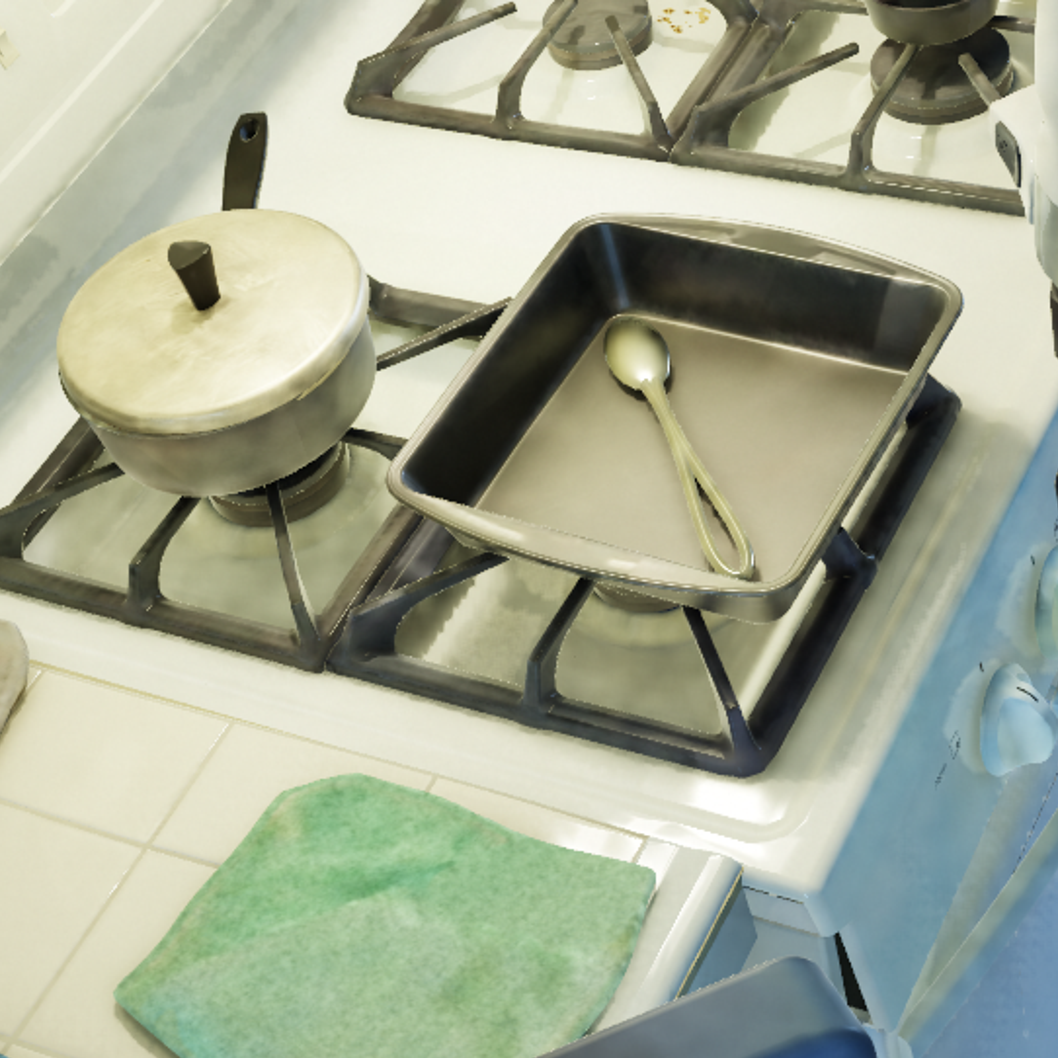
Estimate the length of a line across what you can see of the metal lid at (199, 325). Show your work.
Real size ≈ 16.0 cm
Opposite edges: (60, 372), (364, 270)
Size in pixels = √((364 − 60)² + (372 − 270)²) = 321 px
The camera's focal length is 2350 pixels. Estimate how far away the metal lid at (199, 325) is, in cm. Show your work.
Distance from the camera = focal length × real size / size in pixels = 2350 × 16.0 / 321 = 117.1 cm
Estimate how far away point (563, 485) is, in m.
1.160
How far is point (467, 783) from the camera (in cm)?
107.7
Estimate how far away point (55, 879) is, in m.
1.078
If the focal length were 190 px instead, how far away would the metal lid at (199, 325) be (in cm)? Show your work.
Distance from the camera = focal length × real size / size in pixels = 190 × 16.0 / 321 = 9.5 cm
